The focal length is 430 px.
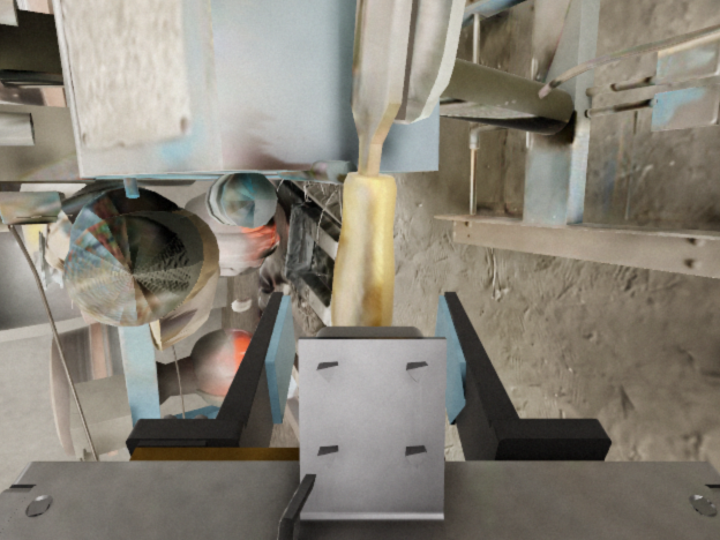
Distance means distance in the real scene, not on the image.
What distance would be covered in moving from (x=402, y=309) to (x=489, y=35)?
85.3 cm

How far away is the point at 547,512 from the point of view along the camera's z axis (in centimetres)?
8.5

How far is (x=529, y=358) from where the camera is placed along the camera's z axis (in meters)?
1.058

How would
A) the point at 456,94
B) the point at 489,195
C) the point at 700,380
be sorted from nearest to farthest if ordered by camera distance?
the point at 456,94 → the point at 700,380 → the point at 489,195

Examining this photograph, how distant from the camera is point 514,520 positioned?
0.273 ft

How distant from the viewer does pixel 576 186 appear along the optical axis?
0.748 m

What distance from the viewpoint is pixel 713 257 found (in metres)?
0.626

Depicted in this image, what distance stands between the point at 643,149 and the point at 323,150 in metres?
0.816

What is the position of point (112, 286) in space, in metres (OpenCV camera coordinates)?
(-0.168, 0.011, 0.289)

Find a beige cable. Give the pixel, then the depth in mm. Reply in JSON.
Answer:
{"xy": [571, 72], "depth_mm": 608}

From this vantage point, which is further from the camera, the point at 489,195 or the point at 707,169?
the point at 489,195

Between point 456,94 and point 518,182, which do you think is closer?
point 456,94

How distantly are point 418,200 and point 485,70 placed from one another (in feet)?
2.448

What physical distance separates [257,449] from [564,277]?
973 millimetres

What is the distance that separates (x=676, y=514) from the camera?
8.5 centimetres

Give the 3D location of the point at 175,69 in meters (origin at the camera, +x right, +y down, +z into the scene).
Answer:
(-0.075, -0.082, 0.173)

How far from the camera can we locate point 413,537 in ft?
0.257

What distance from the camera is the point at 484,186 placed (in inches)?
43.96

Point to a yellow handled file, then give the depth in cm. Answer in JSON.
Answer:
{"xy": [379, 60], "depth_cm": 14.4}
